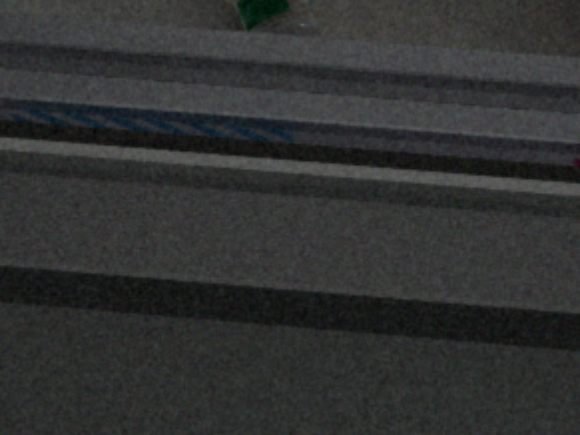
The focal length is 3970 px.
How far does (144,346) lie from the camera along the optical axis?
1278 mm

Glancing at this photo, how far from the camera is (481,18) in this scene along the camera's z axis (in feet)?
7.40

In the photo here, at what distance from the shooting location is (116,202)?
3.718 ft

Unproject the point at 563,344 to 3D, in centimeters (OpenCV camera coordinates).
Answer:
(7.8, 3.6, 113.3)

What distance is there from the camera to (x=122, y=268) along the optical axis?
112.5 centimetres

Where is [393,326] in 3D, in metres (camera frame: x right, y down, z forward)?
(0.030, 0.031, 1.135)

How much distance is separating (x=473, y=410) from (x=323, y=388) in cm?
5.0

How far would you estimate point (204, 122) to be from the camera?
1225 millimetres

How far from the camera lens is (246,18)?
2227 mm

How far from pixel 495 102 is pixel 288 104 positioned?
0.211 ft

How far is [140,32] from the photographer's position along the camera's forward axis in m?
1.23

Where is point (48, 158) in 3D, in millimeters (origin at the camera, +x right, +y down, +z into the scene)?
(-69, -17, 1144)

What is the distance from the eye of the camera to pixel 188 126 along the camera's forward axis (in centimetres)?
122.1

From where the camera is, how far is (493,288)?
1116 mm
